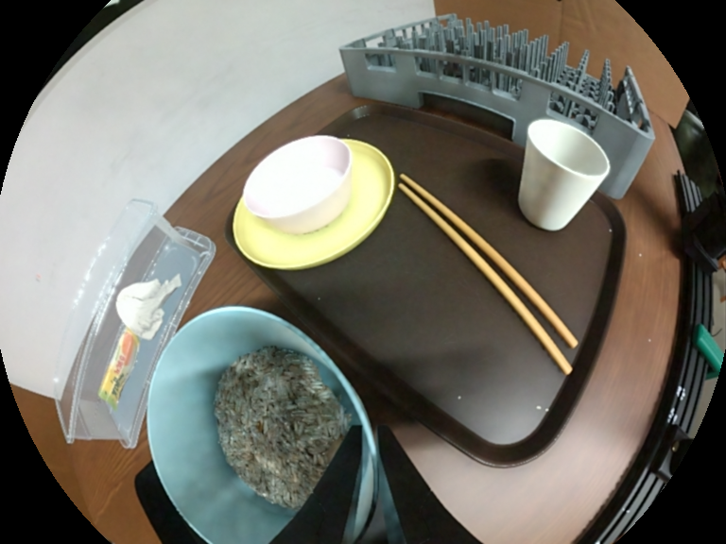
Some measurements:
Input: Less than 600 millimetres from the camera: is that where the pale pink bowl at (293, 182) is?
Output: yes
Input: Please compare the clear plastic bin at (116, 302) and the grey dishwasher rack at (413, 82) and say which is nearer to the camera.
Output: clear plastic bin
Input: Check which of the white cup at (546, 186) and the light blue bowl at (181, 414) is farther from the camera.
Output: white cup
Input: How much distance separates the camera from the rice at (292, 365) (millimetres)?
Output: 117
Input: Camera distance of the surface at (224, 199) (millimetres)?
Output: 340
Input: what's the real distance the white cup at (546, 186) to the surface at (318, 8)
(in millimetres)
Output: 577
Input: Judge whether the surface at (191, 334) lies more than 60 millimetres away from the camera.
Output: yes
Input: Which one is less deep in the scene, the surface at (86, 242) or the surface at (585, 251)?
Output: surface at (585, 251)
